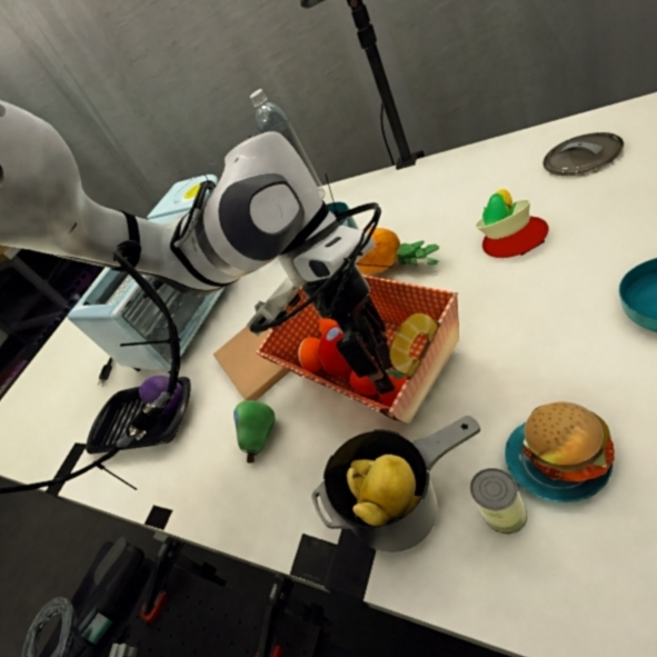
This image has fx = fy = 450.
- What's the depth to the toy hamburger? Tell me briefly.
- Roughly 17.2 in from the viewpoint.
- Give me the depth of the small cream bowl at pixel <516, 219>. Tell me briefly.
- Somewhere near 27.2 in.
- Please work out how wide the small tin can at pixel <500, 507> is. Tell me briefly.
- Probably around 1.7 in.
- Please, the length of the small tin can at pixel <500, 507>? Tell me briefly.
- 2.9 in.
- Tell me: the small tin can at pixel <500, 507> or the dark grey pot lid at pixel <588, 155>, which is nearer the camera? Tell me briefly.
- The closer one is the small tin can.
